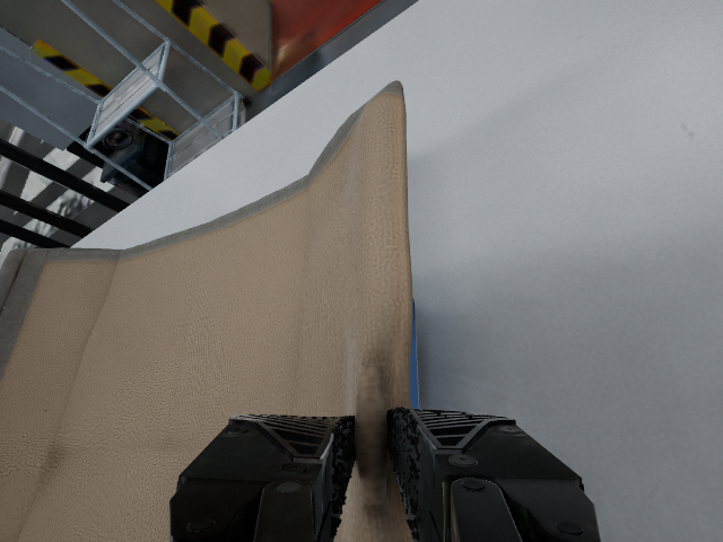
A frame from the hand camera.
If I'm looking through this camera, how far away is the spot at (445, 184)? It's roughly 33.3 centimeters from the lens.
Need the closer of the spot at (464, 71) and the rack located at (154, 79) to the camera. Looks like the spot at (464, 71).
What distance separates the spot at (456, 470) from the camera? 7.7 centimeters or so.
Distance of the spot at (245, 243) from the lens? The camera is 31.4 centimeters from the spot at (245, 243).
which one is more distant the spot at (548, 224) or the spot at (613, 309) The spot at (548, 224) lies farther out.
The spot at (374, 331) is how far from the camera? I'd say 16.4 centimeters.
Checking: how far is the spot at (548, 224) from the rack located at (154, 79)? Just about 190.7 centimeters.
